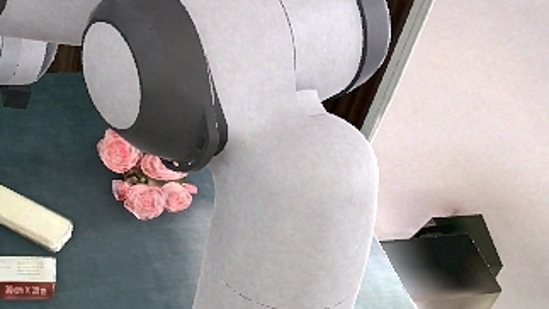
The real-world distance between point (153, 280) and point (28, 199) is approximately 0.21 m.
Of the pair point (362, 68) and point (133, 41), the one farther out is point (362, 68).
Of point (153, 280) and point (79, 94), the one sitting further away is point (79, 94).
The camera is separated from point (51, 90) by 1.60 m.
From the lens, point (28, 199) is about 1.39 m away.
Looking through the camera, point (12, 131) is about 1.51 m away.
